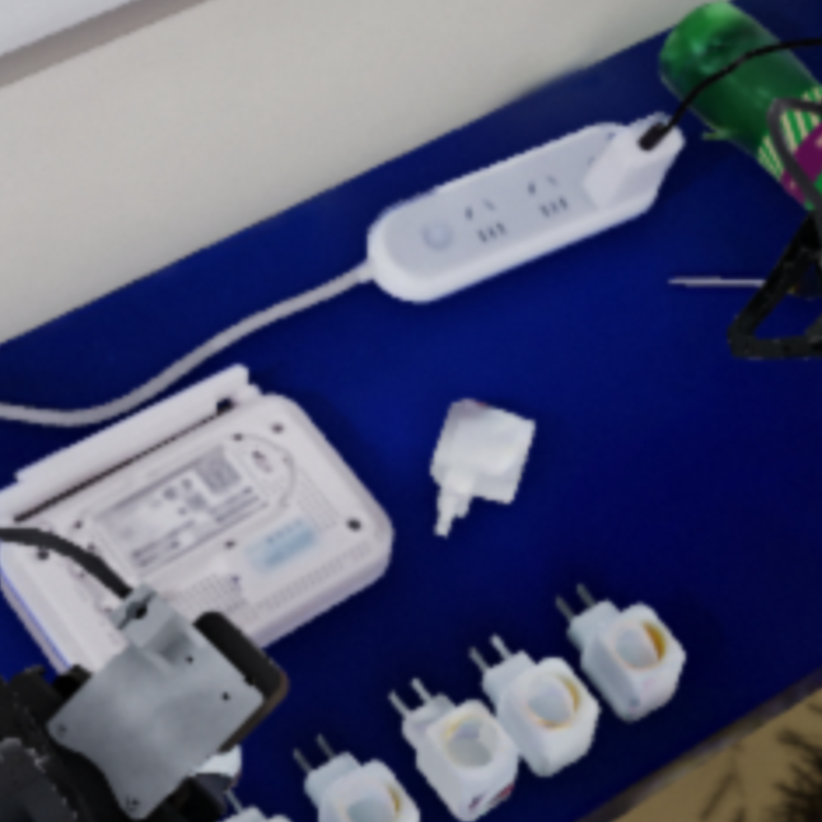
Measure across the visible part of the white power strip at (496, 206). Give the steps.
Physical size ≈ 6.0 cm
Edge pixels: (482, 171), (520, 265)
Size in the image = √((520 - 482)² + (265 - 171)²) = 101 px
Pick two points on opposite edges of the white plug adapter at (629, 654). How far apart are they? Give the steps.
Physical size ≈ 7.7 cm
Edge pixels: (577, 585), (665, 702)
Size in the image = √((665 - 577)² + (702 - 585)²) = 146 px
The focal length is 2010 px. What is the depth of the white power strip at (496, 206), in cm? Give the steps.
Depth = focal length · physical size / size in the image = 2010 · 6.0 / 101 = 119.4 cm
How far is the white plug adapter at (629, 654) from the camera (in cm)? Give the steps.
Depth = focal length · physical size / size in the image = 2010 · 7.7 / 146 = 106.0 cm
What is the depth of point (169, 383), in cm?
111.2
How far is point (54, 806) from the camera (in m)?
0.61
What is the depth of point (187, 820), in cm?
79.2
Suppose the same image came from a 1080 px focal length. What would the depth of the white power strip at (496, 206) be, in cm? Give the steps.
Depth = focal length · physical size / size in the image = 1080 · 6.0 / 101 = 64.2 cm
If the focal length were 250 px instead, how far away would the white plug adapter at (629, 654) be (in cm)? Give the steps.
Depth = focal length · physical size / size in the image = 250 · 7.7 / 146 = 13.2 cm
